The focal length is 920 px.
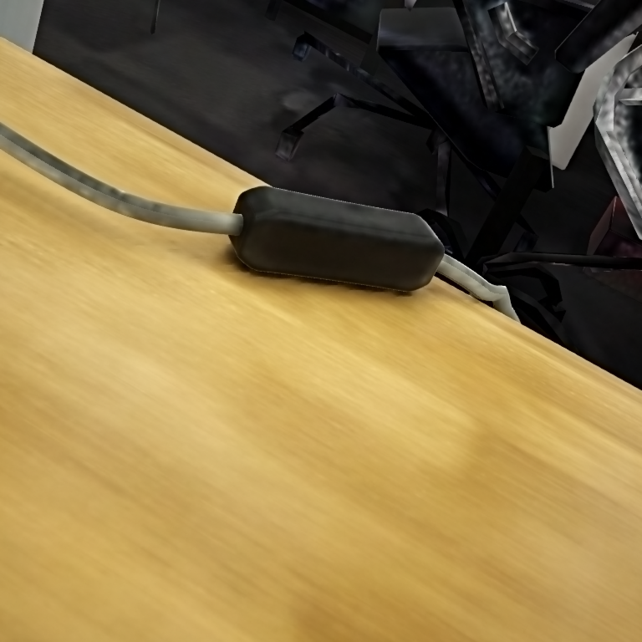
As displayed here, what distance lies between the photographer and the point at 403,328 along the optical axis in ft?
0.85

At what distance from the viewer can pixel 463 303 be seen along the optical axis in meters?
0.29

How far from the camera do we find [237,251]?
0.813 ft

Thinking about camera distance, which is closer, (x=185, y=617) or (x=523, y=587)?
(x=185, y=617)

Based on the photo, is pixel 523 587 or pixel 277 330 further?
pixel 277 330

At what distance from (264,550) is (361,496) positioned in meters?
0.03

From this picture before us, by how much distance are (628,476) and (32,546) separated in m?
0.15

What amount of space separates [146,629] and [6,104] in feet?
0.61

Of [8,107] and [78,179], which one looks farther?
[8,107]

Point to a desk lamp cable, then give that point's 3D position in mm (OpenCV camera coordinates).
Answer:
(21, 149), at (-76, -44, 233)

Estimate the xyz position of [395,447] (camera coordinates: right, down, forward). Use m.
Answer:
(0.017, 0.029, 0.213)

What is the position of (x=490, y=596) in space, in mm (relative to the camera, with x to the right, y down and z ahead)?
(34, 55, 184)

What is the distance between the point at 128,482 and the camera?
0.17m

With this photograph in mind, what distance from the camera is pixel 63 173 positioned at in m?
0.23

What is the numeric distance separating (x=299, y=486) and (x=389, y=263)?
9.3 centimetres

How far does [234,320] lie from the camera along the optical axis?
230 millimetres

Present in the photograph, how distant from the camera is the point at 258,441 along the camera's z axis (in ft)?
0.64

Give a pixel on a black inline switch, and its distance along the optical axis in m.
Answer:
(343, 241), 0.253 m

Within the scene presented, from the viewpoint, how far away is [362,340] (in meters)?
0.24
